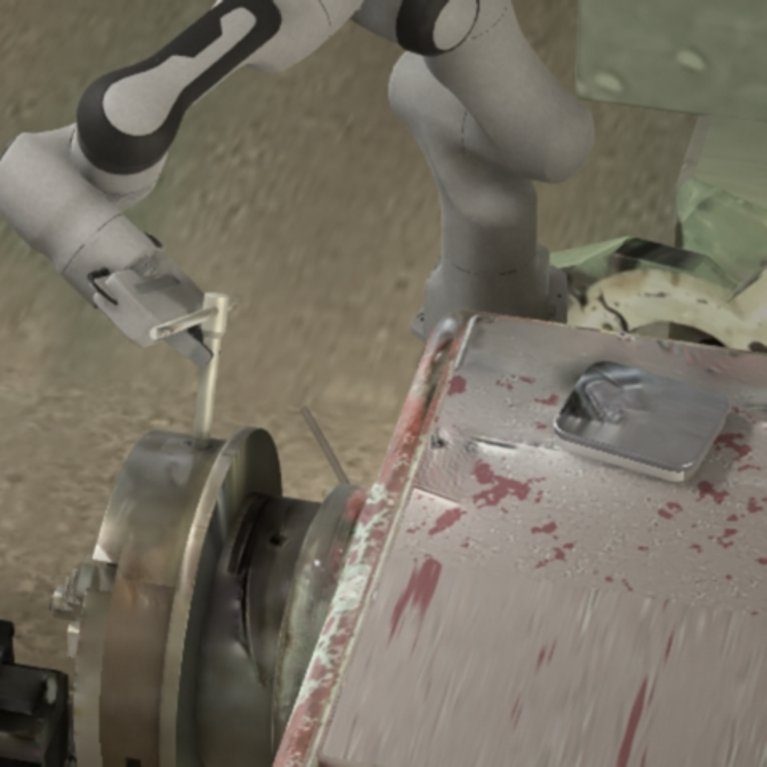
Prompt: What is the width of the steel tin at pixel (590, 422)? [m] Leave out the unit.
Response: 0.15

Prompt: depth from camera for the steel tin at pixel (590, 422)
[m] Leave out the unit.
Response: 3.89

